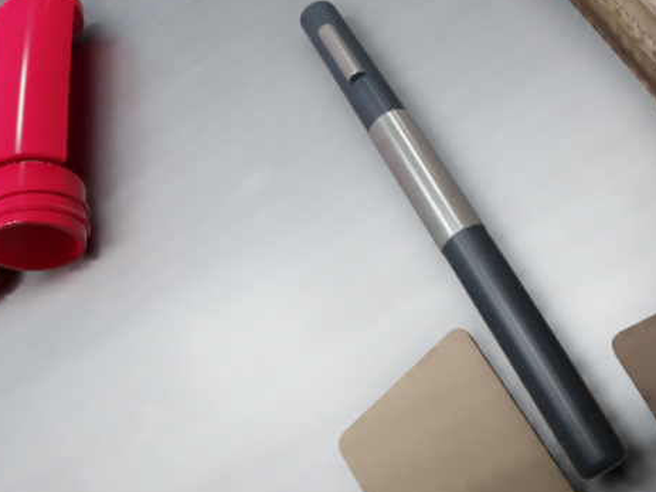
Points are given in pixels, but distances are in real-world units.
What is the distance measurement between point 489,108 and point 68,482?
0.438ft

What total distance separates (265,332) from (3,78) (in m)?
0.100

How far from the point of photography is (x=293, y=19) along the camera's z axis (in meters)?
0.186

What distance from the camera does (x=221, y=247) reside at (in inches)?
6.75

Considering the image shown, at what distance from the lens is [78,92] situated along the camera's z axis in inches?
8.45

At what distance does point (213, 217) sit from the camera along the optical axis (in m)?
0.175

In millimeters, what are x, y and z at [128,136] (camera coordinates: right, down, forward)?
(-55, -30, 198)

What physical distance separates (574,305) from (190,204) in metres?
0.095

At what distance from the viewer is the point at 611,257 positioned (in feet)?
0.433

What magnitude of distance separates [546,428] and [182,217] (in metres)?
0.100

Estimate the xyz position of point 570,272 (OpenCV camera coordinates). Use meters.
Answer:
(0.046, 0.005, 0.134)

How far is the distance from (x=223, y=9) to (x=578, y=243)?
0.119m

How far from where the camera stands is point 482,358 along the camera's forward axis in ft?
0.437

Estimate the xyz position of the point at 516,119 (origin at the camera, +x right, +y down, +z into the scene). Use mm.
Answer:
(39, -27, 149)

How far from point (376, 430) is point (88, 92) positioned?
0.137 metres

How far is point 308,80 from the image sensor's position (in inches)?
6.95

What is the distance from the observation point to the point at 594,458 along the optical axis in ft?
0.369

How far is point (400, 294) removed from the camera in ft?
0.487
